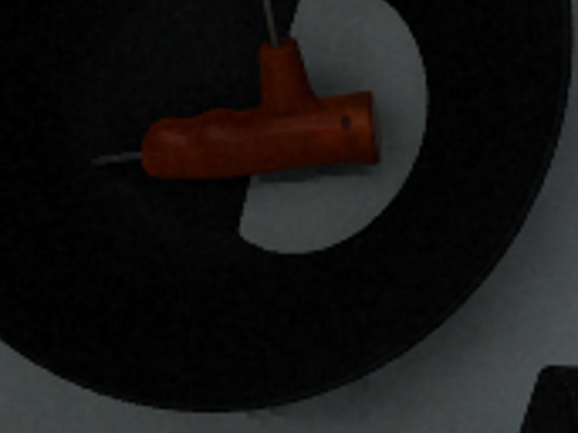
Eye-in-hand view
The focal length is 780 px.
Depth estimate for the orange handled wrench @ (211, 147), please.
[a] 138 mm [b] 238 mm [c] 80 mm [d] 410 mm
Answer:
b
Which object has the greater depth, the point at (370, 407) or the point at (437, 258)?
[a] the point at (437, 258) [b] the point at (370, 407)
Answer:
b
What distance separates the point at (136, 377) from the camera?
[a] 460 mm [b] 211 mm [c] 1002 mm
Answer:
b
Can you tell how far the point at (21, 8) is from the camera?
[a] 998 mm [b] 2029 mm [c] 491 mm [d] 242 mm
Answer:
d
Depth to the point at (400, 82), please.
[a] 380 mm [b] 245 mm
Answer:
b
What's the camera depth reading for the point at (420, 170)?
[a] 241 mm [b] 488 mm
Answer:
a
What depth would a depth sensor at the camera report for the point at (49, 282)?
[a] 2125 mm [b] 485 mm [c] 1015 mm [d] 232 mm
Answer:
d
